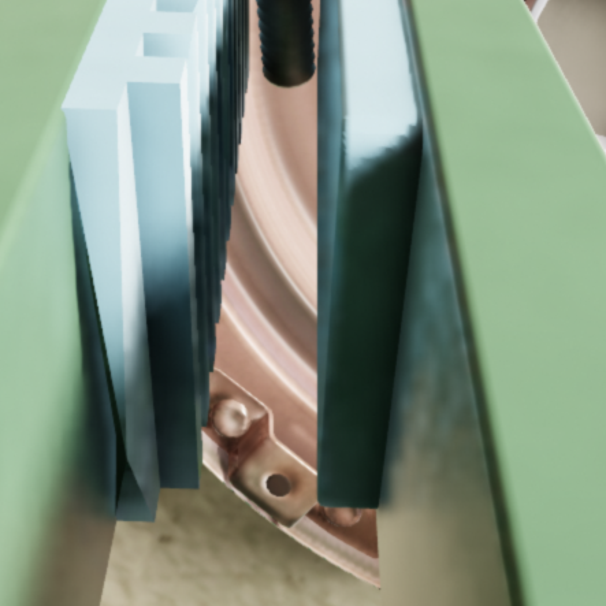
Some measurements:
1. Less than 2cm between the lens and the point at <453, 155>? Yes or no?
No
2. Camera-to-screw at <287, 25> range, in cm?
7.4cm
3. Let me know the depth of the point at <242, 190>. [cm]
16.3cm
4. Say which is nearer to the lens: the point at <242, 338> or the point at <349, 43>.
The point at <349, 43>
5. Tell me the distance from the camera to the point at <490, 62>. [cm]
3.6cm
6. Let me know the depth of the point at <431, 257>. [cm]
3.2cm
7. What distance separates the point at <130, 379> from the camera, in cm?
3.9cm
